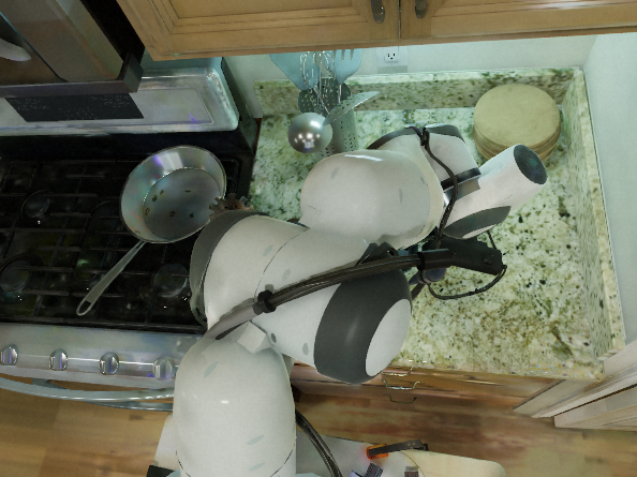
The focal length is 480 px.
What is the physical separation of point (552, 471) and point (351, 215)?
1.607m

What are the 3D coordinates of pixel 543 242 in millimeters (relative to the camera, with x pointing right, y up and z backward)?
(472, -9, -1007)

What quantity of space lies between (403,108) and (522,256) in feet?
1.545

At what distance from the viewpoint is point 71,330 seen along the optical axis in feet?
3.579

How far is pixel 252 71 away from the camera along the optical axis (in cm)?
118.0

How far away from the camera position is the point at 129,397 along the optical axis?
1.074m

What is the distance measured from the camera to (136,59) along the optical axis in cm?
71.8

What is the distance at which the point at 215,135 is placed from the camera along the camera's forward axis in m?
1.181

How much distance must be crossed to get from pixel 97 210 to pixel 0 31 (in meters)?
0.713

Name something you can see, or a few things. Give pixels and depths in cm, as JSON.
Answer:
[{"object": "round mat", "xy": [502, 115], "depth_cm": 105.7}, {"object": "stove grate", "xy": [153, 298], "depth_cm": 108.2}, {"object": "steel frying pan", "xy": [159, 197], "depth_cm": 119.5}]

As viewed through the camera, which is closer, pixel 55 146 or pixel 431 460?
pixel 431 460

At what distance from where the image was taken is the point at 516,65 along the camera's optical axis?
107.9 centimetres

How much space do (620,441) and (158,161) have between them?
1.706 m

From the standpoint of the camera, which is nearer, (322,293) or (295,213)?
(322,293)

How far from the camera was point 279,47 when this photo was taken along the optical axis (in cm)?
69.8

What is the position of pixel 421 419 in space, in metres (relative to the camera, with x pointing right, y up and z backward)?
(0.375, -0.656, -1.734)

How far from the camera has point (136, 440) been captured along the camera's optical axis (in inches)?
73.96

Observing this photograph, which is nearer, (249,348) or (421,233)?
(249,348)
